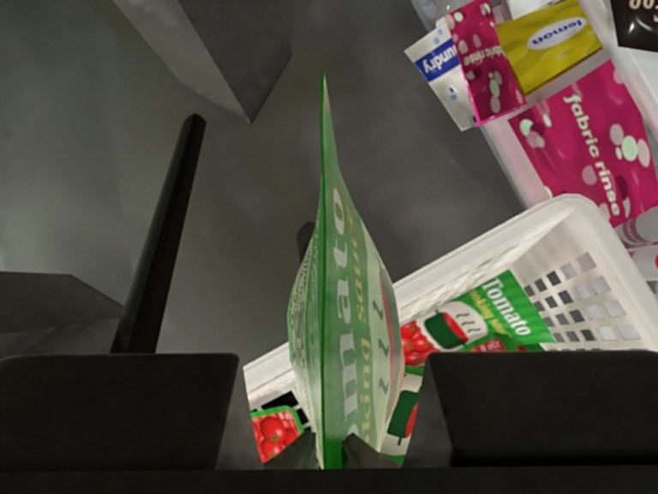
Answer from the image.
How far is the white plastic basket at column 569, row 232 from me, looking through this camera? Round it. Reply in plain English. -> Roughly 20 inches from the viewpoint.
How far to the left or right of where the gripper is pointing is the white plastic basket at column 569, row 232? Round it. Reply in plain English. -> 7 inches to the right to line up with the white plastic basket at column 569, row 232.
